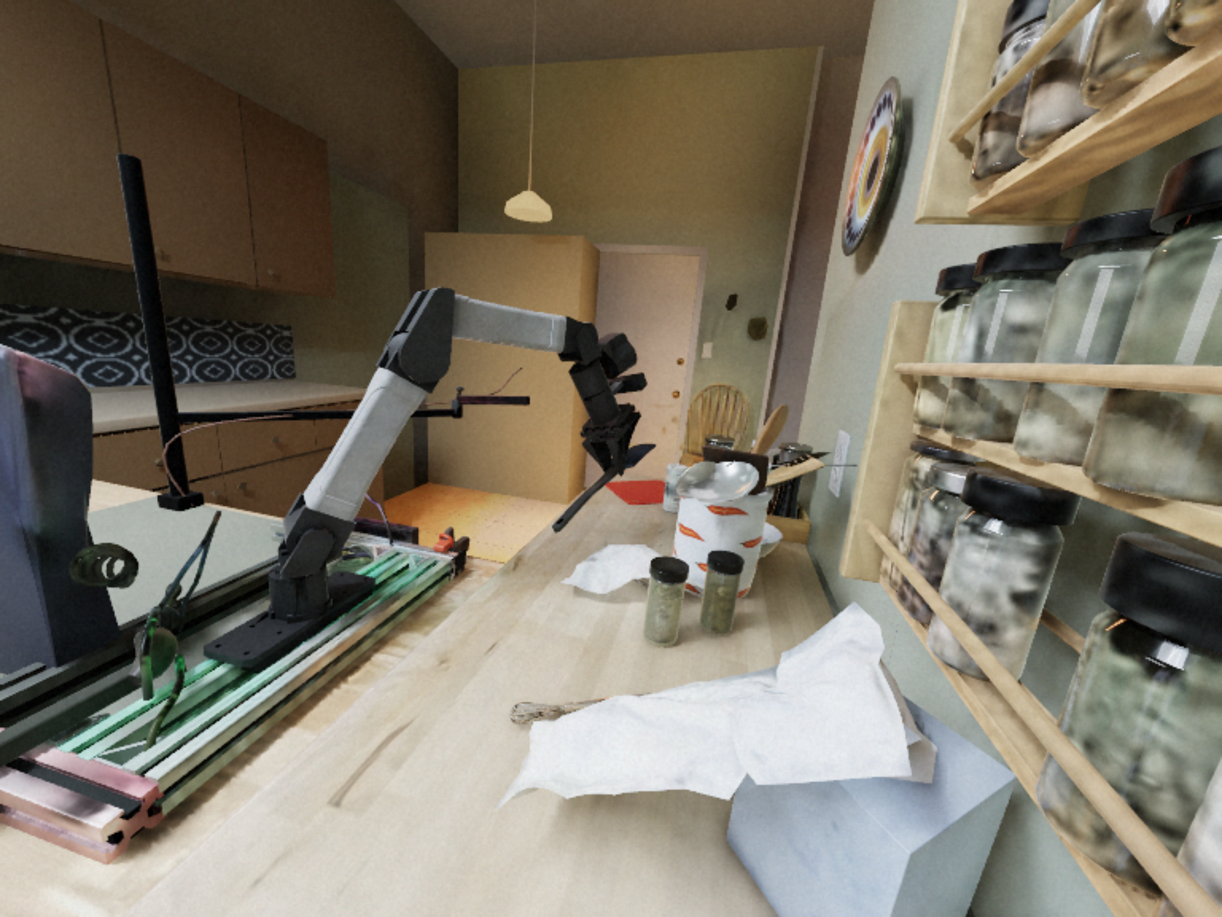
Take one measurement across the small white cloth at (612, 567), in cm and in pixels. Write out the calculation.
Actual size ≈ 15.1 cm
Endpoints: (569, 584), (655, 551)
Size in the image = √((655 - 569)² + (584 - 551)²) = 92 px
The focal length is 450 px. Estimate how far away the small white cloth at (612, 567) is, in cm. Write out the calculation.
Depth = focal length × actual size / size in the image = 450 × 15.1 / 92 = 73.9 cm
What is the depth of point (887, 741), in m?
0.247
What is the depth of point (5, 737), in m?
0.378
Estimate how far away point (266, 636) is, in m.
0.541
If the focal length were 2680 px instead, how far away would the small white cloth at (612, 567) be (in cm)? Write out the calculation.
Depth = focal length × actual size / size in the image = 2680 × 15.1 / 92 = 439.9 cm
